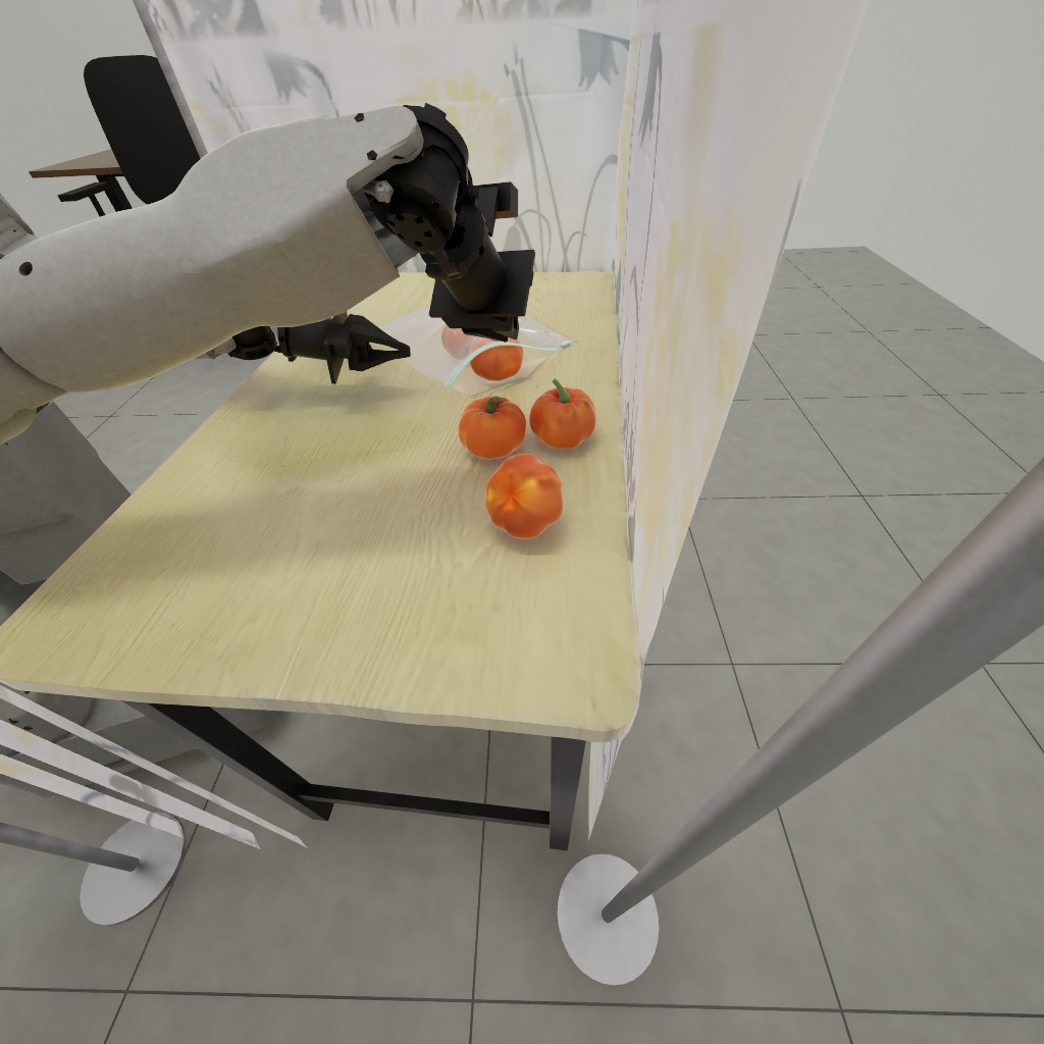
<question>With the gripper opened to 30 millimeters, will the orange pumpkin near column 526, row 508 fit between the fingers? Write 1 for yes and 0 for no.</question>
<answer>0</answer>
